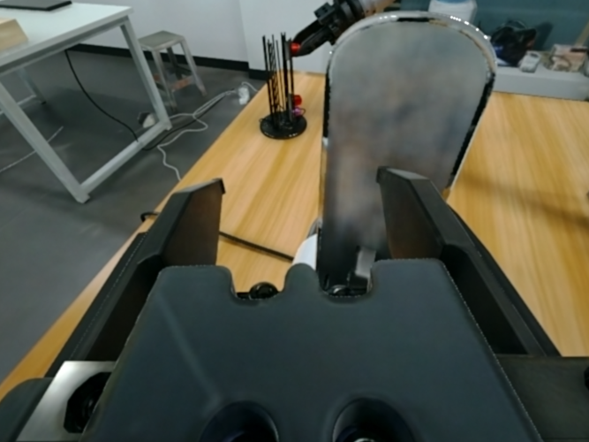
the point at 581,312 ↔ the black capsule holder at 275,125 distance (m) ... 0.57
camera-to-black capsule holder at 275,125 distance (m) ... 0.63
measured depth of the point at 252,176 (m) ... 0.56
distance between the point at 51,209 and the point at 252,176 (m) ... 1.55
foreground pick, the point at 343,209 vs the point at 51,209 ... point at 343,209
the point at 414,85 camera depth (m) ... 0.09
